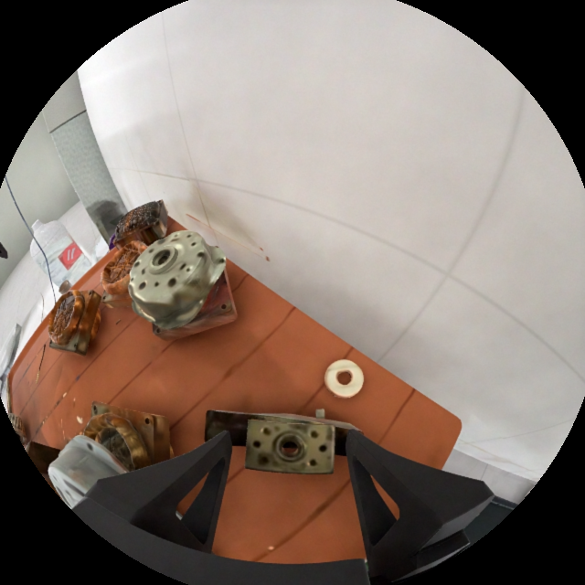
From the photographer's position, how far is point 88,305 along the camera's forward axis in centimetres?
16.2

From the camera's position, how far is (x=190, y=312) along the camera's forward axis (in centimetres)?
14.2

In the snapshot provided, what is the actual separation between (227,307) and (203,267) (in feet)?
0.12

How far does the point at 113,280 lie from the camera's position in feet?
0.55

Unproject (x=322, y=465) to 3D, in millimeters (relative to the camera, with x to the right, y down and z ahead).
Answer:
(15, 89, 84)

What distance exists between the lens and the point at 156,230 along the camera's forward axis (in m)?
0.24

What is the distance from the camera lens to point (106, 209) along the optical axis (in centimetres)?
73.6

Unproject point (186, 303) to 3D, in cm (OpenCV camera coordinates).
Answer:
(-7.6, 0.8, 14.0)

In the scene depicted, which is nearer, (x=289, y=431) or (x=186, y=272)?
(x=289, y=431)

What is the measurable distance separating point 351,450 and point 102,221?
1.28 metres

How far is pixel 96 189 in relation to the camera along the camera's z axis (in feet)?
2.08

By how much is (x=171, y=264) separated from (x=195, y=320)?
0.154 feet

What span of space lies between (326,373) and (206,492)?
0.11 m

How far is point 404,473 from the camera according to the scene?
42 millimetres

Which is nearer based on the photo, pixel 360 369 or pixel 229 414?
pixel 229 414

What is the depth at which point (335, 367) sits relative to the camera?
152 mm
